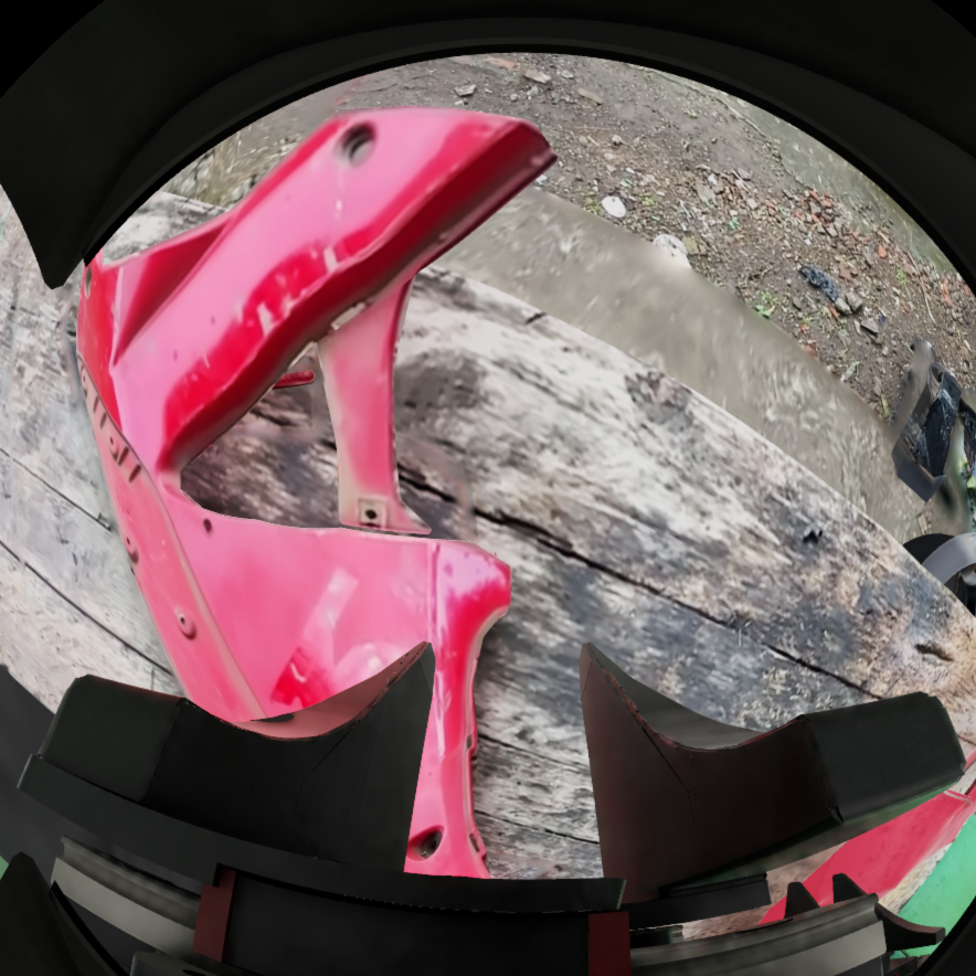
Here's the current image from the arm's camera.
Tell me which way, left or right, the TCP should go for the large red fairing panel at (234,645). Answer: left
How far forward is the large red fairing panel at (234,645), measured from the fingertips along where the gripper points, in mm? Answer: about 43 mm
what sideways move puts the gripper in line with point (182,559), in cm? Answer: 19.2 cm to the left
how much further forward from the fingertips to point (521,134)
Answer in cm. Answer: about 10.8 cm
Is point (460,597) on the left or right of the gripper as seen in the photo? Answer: left
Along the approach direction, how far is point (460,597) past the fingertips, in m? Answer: about 0.071 m
